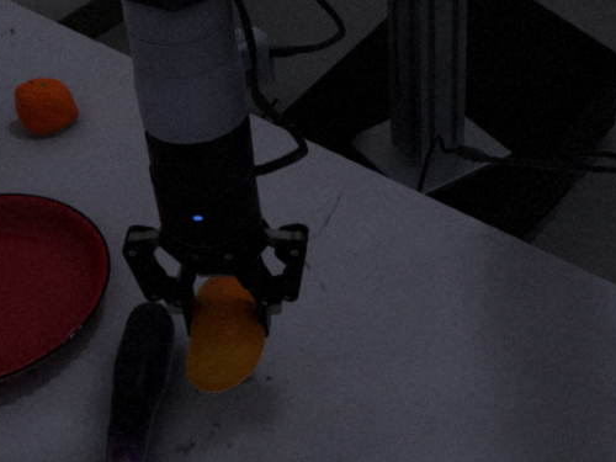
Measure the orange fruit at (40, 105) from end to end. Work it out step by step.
True size: about 6.1 cm
Endpoints: (18, 116), (71, 92)
Apparent size = sqrt((71 - 18)^2 + (116 - 92)^2) = 58 px
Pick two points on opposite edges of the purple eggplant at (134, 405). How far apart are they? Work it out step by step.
True size: about 3.6 cm
Endpoints: (111, 401), (155, 410)
Apparent size = sqrt((155 - 111)^2 + (410 - 401)^2) = 45 px
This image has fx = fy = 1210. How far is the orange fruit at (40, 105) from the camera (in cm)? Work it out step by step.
Distance from the camera = focal length * true size / apparent size = 1210 * 6.1 / 58 = 127.3 cm
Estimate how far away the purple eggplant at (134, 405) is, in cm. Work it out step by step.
Distance from the camera = focal length * true size / apparent size = 1210 * 3.6 / 45 = 96.8 cm
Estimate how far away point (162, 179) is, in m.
0.84
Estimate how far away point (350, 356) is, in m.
1.01
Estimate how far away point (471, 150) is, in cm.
112.4
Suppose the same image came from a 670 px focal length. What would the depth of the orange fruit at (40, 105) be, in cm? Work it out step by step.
Distance from the camera = focal length * true size / apparent size = 670 * 6.1 / 58 = 70.5 cm
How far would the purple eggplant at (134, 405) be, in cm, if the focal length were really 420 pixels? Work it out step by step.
Distance from the camera = focal length * true size / apparent size = 420 * 3.6 / 45 = 33.6 cm
